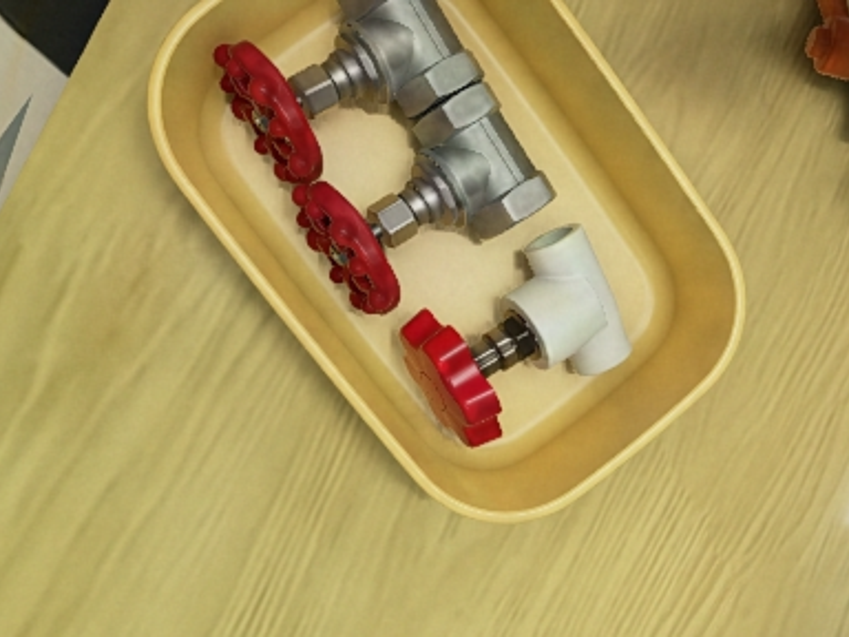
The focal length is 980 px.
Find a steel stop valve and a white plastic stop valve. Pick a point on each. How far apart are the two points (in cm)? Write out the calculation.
Steel stop valve: at (414, 49), depth ≈ 40.9 cm
White plastic stop valve: at (547, 337), depth ≈ 41.9 cm
Difference in the image plane ≈ 13.3 cm
Depth difference = 41.9 − 40.9 = 1.0 cm
Distance = √(difference in the image plane² + depth difference²) = √(13.3² + 1.0²) = 13.3 cm
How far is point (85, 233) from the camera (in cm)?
42.2
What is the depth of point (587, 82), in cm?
41.4
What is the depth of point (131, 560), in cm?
43.0
